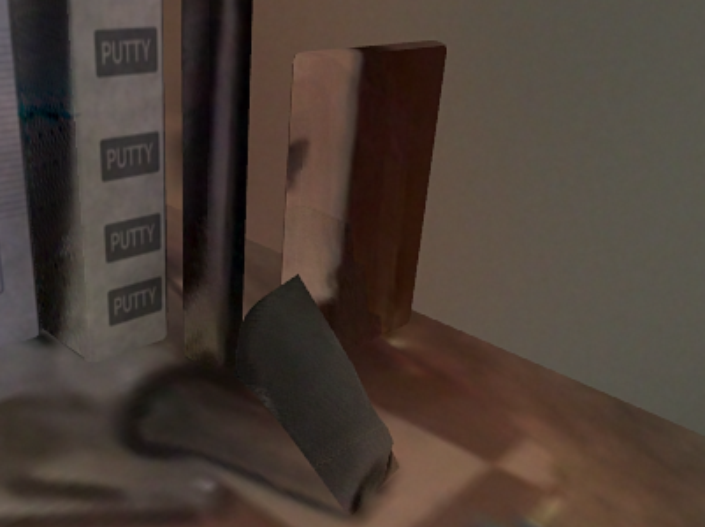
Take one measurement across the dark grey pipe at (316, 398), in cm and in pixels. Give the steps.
Real size ≈ 10.6 cm
Opposite edges: (279, 421), (356, 375)
Size in pixels = √((356 − 279)² + (421 − 375)²) = 90 px
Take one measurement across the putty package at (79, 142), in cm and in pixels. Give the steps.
Real size ≈ 21.6 cm
Opposite edges: (24, 145), (165, 139)
Size in pixels = √((165 − 24)² + (145 − 139)²) = 141 px
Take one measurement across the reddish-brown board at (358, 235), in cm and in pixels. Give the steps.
Real size ≈ 50.3 cm
Opposite edges: (353, 349), (369, 45)
Size in pixels = √((369 − 353)² + (349 − 45)²) = 304 px
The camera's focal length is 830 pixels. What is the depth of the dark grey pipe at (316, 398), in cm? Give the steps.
Depth = focal length × real size / size in pixels = 830 × 10.6 / 90 = 97.8 cm
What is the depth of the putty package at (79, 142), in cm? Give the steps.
Depth = focal length × real size / size in pixels = 830 × 21.6 / 141 = 127.1 cm
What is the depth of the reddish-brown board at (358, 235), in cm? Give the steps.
Depth = focal length × real size / size in pixels = 830 × 50.3 / 304 = 137.3 cm
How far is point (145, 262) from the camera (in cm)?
134.8
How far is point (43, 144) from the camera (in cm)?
124.8
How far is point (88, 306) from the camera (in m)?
1.308
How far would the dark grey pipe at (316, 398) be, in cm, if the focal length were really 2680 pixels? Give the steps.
Depth = focal length × real size / size in pixels = 2680 × 10.6 / 90 = 315.6 cm
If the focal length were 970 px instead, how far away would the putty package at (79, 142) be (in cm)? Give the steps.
Depth = focal length × real size / size in pixels = 970 × 21.6 / 141 = 148.6 cm
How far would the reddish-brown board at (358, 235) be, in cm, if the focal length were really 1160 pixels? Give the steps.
Depth = focal length × real size / size in pixels = 1160 × 50.3 / 304 = 191.9 cm
